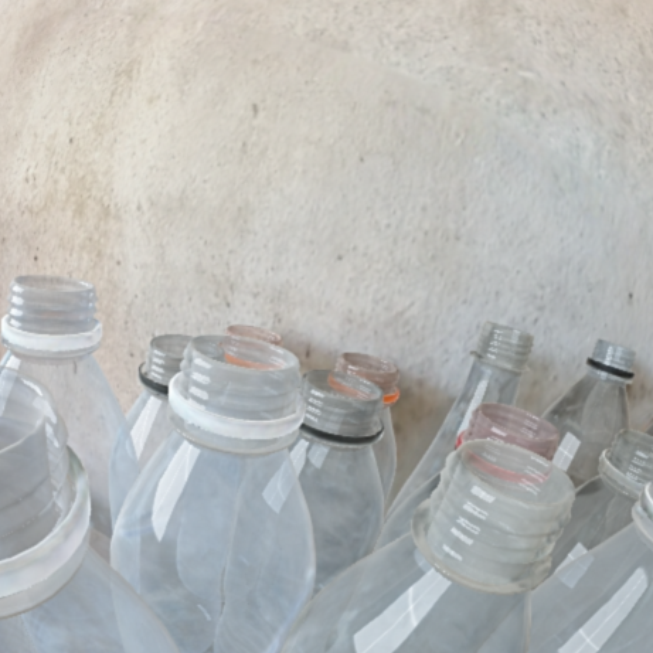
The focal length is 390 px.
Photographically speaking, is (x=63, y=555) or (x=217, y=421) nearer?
(x=63, y=555)

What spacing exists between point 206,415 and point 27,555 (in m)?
0.047

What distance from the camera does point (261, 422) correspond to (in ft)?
0.238

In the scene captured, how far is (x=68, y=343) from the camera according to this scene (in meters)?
0.083

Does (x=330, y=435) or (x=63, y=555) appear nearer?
(x=63, y=555)

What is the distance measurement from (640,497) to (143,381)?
0.544 feet

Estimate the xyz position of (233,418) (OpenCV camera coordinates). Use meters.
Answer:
(-0.018, 0.018, 0.071)

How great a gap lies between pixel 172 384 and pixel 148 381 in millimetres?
66

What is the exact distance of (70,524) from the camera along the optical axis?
29 mm

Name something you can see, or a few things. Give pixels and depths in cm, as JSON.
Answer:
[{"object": "standing bottle", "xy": [12, 597], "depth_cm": 2.2}]

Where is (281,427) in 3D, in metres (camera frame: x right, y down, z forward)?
(-0.009, 0.020, 0.075)

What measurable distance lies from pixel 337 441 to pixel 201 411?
0.064 metres

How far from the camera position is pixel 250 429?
7.1 centimetres

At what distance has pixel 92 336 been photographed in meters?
0.091

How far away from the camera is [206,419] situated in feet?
0.230

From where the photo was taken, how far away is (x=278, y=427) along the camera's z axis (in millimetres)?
75

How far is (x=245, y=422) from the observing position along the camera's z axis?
7.1cm

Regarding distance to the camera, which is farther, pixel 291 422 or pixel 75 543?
pixel 291 422
